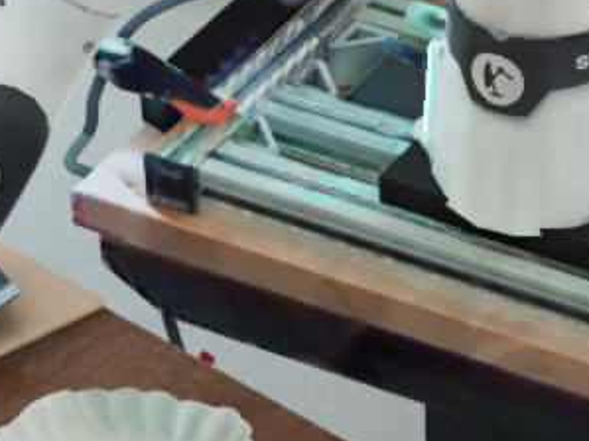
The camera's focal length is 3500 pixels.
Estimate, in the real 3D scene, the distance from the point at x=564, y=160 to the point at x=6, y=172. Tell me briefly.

About 0.6 m.

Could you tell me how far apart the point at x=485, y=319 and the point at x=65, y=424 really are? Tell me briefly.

Estimated: 0.3 m.

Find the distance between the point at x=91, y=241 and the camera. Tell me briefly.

I'd estimate 3.6 m.

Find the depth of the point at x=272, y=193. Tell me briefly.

Depth: 2.3 m.

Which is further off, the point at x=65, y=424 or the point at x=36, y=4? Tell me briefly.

the point at x=65, y=424

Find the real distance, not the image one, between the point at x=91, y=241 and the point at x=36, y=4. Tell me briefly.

They're about 2.0 m apart.

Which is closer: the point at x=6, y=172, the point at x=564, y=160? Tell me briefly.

The point at x=6, y=172 is closest.

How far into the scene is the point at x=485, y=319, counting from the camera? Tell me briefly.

Close to 2.2 m.

